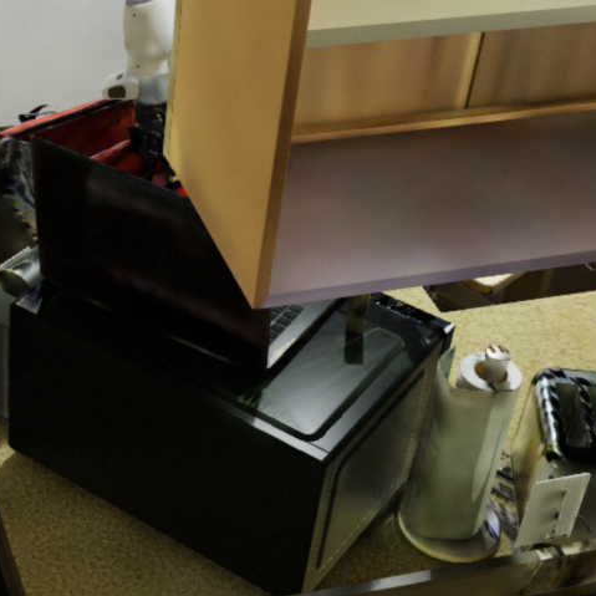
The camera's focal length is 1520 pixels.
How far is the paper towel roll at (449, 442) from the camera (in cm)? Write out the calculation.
Real size: about 11.4 cm
Edge pixels: (419, 434), (501, 456)
Size in pixels = sqrt((501 - 419)^2 + (456 - 434)^2) = 85 px
Distance = focal length * real size / size in pixels = 1520 * 11.4 / 85 = 203.9 cm
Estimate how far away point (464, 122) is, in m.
1.89
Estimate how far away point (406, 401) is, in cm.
205.6
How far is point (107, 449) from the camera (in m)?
2.13
